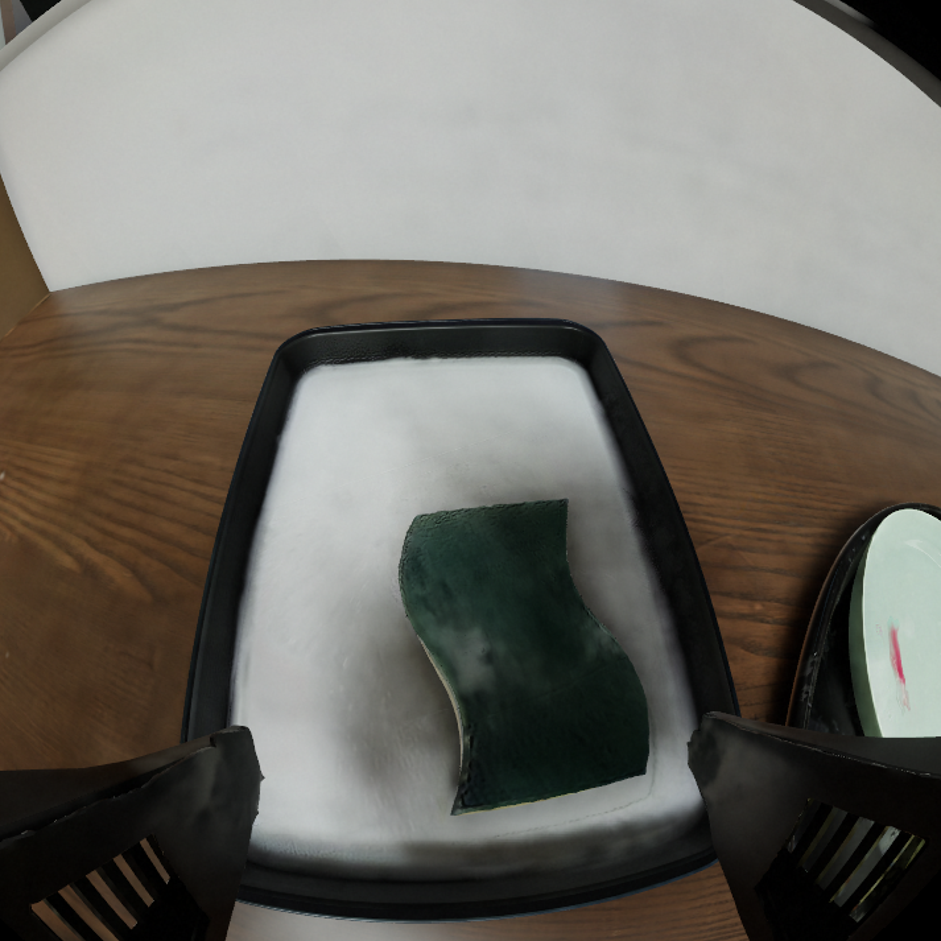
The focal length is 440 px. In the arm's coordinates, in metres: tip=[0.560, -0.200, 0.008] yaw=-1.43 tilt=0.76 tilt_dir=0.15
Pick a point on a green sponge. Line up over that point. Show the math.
Green sponge: at (459, 582)
Going straight down, the gripper lands at: (472, 765)
Gap right in the image ≈ -0.004 m
Gap up in the image ≈ 0.064 m
Image right, in the arm's axes = (cos(yaw), sin(yaw)) = (cos(-1.43), sin(-1.43)) = (0.140, -0.990)
Image up, in the arm's axes = (-sin(yaw), cos(yaw)) = (0.990, 0.140)
Move = gap right × image right + gap up × image up = -0.004 × (0.140, -0.990) + 0.064 × (0.990, 0.140) = (0.063, 0.013) m
New position = tip + move = (0.560, -0.200) + (0.063, 0.013) = (0.623, -0.187) m
Length of the move = √(0.063² + 0.013²) = 0.064 m
Lined up to begin with (within 0.02 m)? 0.064 ≥ 0.02, so no
